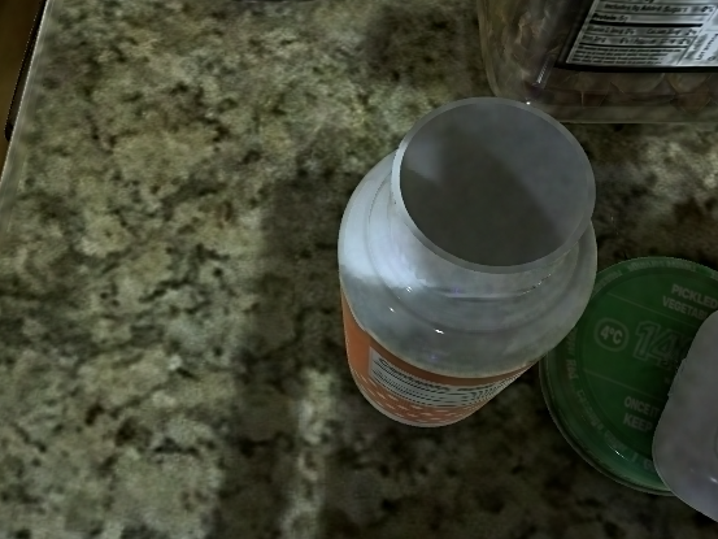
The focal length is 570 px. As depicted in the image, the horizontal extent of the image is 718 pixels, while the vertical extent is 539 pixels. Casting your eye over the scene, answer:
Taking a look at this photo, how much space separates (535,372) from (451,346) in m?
0.10

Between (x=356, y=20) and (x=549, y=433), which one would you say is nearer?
(x=549, y=433)

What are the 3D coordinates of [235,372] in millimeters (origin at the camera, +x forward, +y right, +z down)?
(182, -40, 33)

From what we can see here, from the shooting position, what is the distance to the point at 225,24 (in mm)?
238

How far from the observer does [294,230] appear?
0.20 m

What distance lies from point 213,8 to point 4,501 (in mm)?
198

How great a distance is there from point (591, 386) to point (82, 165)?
0.626 feet

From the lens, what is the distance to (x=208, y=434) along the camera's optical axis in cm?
17.4

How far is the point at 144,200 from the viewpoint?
0.21 meters

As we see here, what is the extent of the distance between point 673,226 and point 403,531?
140 millimetres

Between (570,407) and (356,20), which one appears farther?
(356,20)

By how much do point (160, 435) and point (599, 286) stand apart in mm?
144

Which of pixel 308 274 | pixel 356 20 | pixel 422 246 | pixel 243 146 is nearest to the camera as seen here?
pixel 422 246

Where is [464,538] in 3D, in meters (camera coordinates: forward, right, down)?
(0.162, 0.031, 0.079)

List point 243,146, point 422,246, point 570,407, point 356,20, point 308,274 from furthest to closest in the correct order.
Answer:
1. point 356,20
2. point 243,146
3. point 308,274
4. point 570,407
5. point 422,246

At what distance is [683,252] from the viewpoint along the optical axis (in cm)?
19.8

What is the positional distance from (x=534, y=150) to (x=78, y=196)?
0.17 m

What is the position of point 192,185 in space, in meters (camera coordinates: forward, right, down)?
(0.209, -0.060, -0.030)

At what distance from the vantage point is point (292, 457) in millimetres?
171

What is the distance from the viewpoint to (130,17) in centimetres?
24.0

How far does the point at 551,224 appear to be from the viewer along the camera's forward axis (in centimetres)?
10.5

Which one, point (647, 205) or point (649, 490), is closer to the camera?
point (649, 490)

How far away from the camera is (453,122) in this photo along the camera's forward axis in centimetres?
9.8
